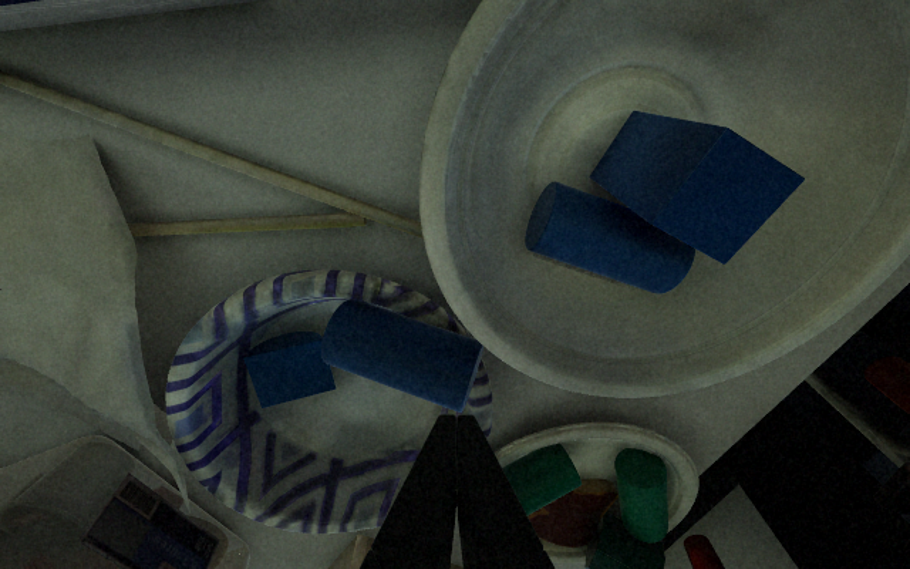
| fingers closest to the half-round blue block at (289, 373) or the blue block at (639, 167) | the blue block |
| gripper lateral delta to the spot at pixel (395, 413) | left: 35 mm |
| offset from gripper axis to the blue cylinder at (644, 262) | right: 73 mm, up: 13 mm |
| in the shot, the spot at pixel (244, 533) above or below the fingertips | below |
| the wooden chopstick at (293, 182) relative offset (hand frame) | left: 70 mm, up: 35 mm, forward: 101 mm |
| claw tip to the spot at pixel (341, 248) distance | 118 mm |
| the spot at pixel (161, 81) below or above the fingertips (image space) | above |
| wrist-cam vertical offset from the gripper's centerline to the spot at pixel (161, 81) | up: 74 mm |
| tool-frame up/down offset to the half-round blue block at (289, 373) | down: 52 mm |
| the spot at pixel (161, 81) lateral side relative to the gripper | left |
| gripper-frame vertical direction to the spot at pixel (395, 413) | down |
